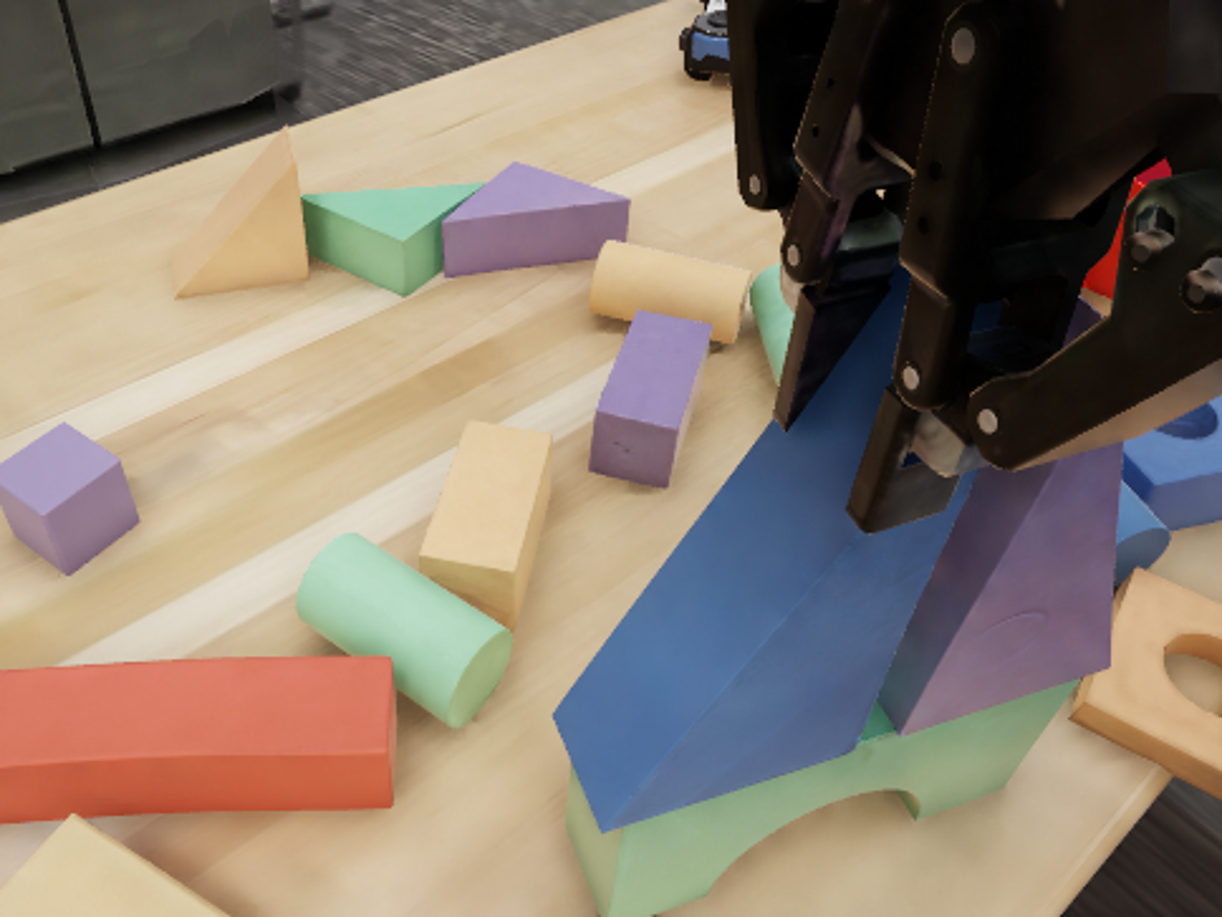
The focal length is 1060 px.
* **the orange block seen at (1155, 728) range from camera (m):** 0.373
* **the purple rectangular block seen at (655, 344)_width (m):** 0.042
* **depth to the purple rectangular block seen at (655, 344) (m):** 0.485
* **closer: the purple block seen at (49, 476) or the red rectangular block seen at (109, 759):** red rectangular block
